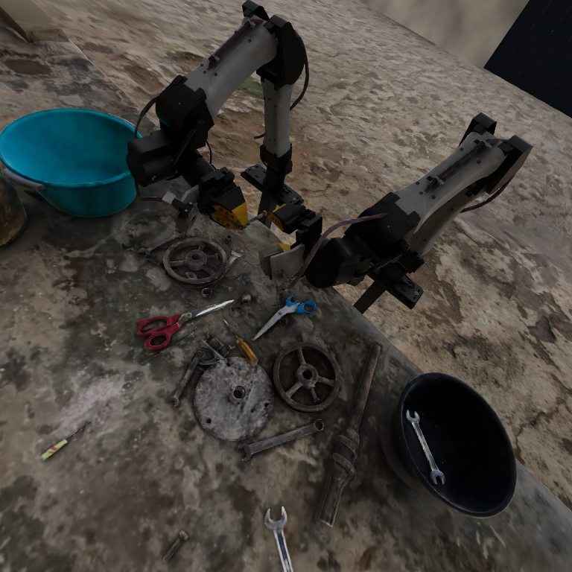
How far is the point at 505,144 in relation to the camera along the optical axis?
0.424 metres

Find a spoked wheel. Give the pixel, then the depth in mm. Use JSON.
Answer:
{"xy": [195, 261], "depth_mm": 690}

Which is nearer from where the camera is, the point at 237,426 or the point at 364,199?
the point at 237,426

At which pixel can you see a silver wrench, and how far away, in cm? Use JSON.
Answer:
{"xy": [281, 546], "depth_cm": 46.2}

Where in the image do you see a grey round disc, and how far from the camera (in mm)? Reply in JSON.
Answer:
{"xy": [210, 386], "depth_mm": 561}

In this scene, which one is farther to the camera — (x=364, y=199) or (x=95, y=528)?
(x=364, y=199)

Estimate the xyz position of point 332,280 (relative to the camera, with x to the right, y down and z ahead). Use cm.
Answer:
(6.4, -0.8, 40.0)

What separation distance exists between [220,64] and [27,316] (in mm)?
591

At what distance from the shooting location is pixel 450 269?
5.979 ft

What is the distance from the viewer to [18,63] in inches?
39.68

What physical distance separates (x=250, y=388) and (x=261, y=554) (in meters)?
0.253

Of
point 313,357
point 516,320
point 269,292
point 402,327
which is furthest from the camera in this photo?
point 516,320

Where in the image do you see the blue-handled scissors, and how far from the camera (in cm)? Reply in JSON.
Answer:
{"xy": [293, 306], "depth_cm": 71.4}

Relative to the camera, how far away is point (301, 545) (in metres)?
0.470

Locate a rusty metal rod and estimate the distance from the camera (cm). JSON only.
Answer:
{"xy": [348, 449], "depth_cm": 53.5}

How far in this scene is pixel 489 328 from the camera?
158.5 cm

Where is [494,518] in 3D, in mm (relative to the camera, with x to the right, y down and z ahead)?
(410, 455, 567)

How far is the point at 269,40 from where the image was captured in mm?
503

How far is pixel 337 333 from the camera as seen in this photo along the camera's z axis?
711mm

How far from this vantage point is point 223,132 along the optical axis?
81.12 inches

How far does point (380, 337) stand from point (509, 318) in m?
1.466

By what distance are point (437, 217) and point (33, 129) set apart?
947 millimetres

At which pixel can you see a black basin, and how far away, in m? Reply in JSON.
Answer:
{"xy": [477, 434], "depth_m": 0.585}
